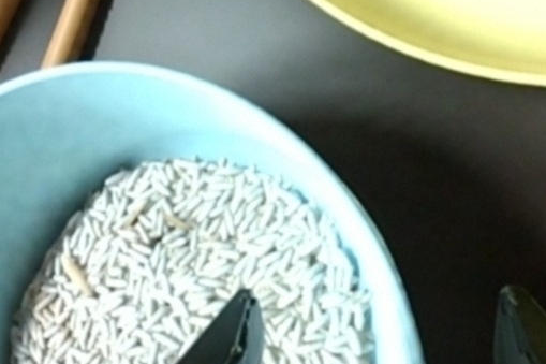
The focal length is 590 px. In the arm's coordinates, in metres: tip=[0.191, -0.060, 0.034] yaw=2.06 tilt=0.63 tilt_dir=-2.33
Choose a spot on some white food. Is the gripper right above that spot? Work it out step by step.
White food: at (165, 309)
Spot straight below the gripper: (395, 295)
Gap right in the image ≈ -0.051 m
Gap up in the image ≈ -0.006 m
Image right, in the arm's axes = (cos(yaw), sin(yaw)) = (cos(2.06), sin(2.06)) = (-0.470, 0.883)
Image up, in the arm's axes = (-sin(yaw), cos(yaw)) = (-0.883, -0.470)
Move = gap right · image right + gap up · image up = -0.051 · (-0.470, 0.883) + (-0.006) · (-0.883, -0.470) = (0.029, -0.042) m
Target = tip + move = (0.191, -0.060) + (0.029, -0.042) = (0.220, -0.102) m
Length of the move = √(0.029² + (-0.042)²) = 0.051 m
Lined up (within 0.02 m)? 0.051 ≥ 0.02, so no
